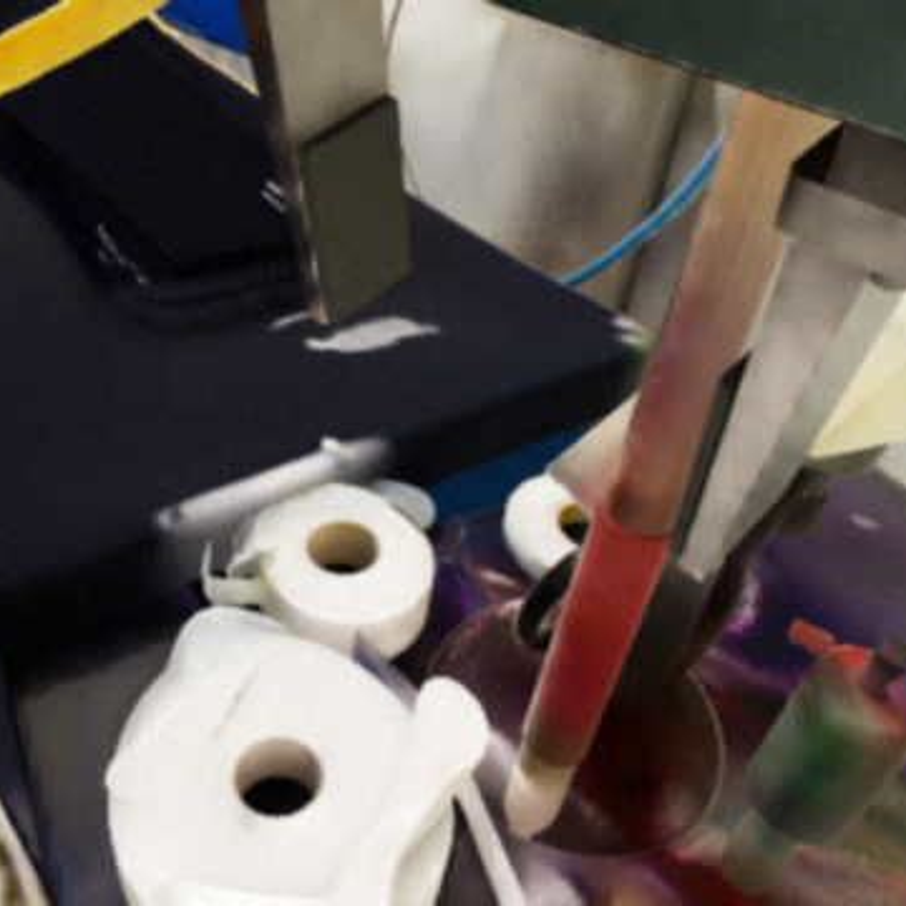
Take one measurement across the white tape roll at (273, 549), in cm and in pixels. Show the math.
Real span ~ 10.4 cm
Edges: (239, 528), (427, 601)
Span in pixels = sqrt((427 - 239)**2 + (601 - 528)**2) = 202 px
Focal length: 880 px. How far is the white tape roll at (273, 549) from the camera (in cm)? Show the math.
Distance from the camera = focal length * real span / span in pixels = 880 * 10.4 / 202 = 45.3 cm
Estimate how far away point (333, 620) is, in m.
0.40
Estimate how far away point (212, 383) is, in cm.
52.1
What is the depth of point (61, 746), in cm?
37.7
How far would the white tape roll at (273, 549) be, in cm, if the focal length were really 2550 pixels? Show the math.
Distance from the camera = focal length * real span / span in pixels = 2550 * 10.4 / 202 = 131.3 cm
